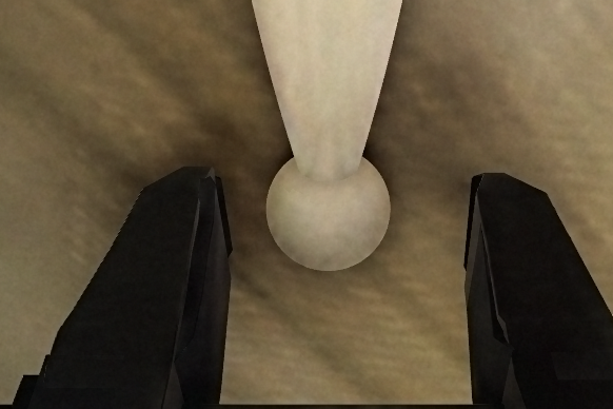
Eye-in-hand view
Input: distance from camera to the surface at column 448, row 8 in mm?
Output: 135 millimeters
Input: Is the surface at column 290, row 336 less than 58 millimeters away from the gripper tips or not?
Output: yes
Input: Camera view: the surface at column 448, row 8 left or right of the gripper?
Output: right
Input: whats the distance to the surface at column 259, row 154 from the gripper fingers
Use mm.
Output: 21 millimeters
